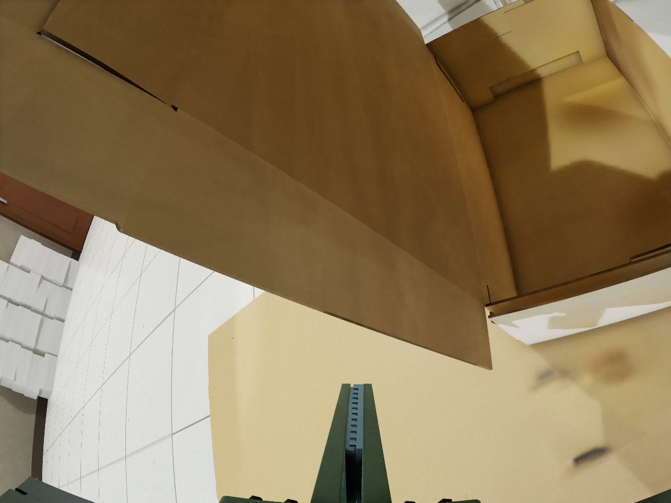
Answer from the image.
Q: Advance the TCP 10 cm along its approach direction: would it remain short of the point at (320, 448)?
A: Yes.
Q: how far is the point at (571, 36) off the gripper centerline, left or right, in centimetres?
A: My estimate is 22.2 cm right.
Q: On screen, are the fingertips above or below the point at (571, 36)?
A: In the photo, the fingertips are below the point at (571, 36).
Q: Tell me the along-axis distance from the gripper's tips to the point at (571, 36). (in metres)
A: Roughly 0.185 m.
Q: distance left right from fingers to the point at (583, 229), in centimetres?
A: 18.6 cm right.
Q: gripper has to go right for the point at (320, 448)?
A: No.
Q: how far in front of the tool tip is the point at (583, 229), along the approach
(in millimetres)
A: Roughly 137 mm ahead of the tips.
